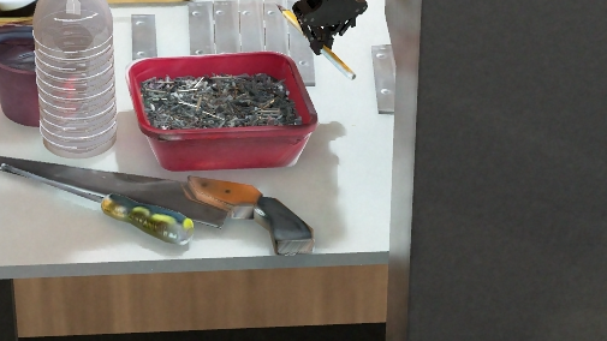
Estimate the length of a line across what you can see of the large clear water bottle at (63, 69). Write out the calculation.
Actual size ≈ 8.8 cm
Opposite edges: (36, 71), (114, 68)
Size in pixels = √((114 − 36)² + (71 − 68)²) = 78 px
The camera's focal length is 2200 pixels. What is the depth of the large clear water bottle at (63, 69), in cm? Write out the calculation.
Distance from the camera = focal length × actual size ÷ size in pixels = 2200 × 8.8 ÷ 78 = 248.2 cm
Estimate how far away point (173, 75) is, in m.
2.622
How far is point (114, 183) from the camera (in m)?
2.507
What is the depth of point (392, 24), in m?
2.246
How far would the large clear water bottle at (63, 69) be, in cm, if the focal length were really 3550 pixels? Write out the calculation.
Distance from the camera = focal length × actual size ÷ size in pixels = 3550 × 8.8 ÷ 78 = 400.5 cm
